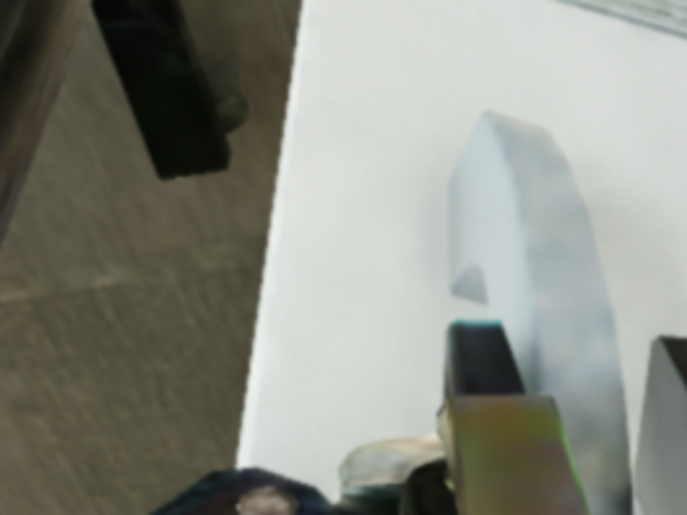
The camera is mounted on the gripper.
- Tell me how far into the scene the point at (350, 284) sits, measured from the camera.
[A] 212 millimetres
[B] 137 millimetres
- [A]
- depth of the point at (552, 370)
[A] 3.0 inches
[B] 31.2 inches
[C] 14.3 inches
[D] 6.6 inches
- [D]
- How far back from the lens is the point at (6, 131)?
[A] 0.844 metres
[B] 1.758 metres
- [A]
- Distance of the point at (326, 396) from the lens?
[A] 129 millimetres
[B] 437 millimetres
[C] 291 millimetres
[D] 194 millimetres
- [D]
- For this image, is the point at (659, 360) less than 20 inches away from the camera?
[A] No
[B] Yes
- [B]
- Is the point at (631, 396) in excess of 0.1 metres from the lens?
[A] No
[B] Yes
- [B]
